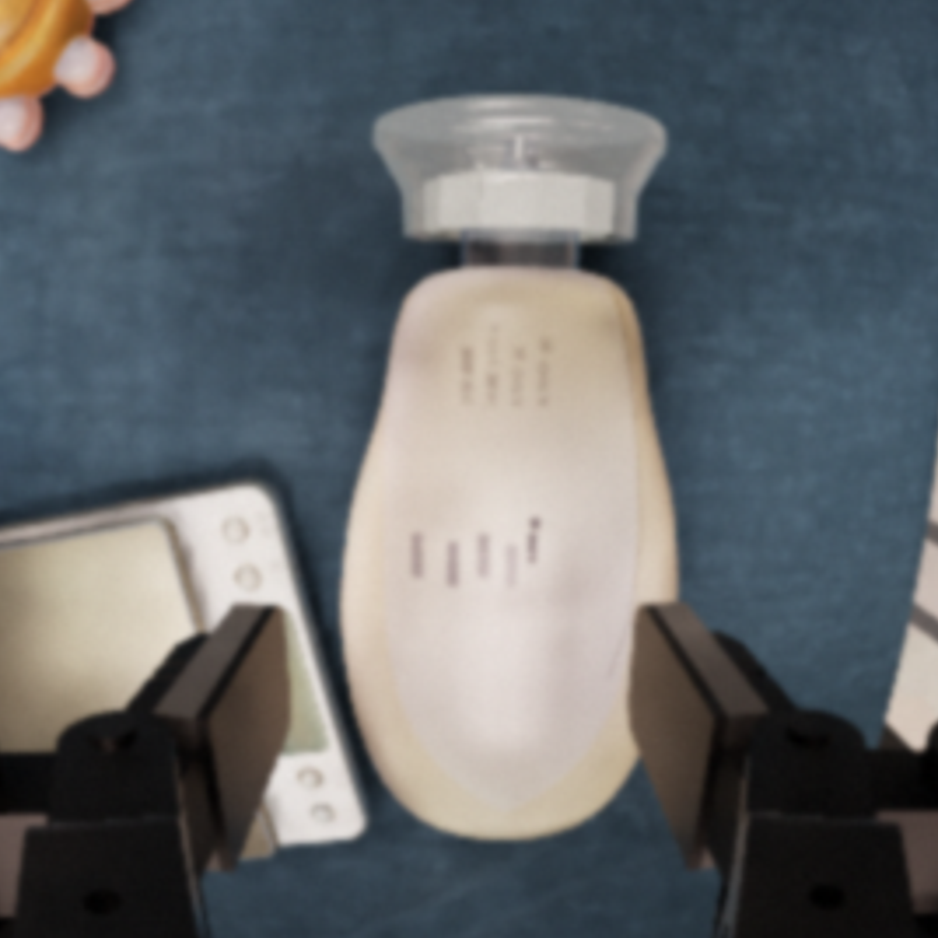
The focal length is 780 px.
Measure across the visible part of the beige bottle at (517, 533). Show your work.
Real size ≈ 6.6 cm
Edges: (350, 525), (674, 542)
Apparent size = √((674 − 350)² + (542 − 525)²) = 324 px
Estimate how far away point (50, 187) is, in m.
0.18
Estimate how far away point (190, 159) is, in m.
0.18
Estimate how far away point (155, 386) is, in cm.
18.5
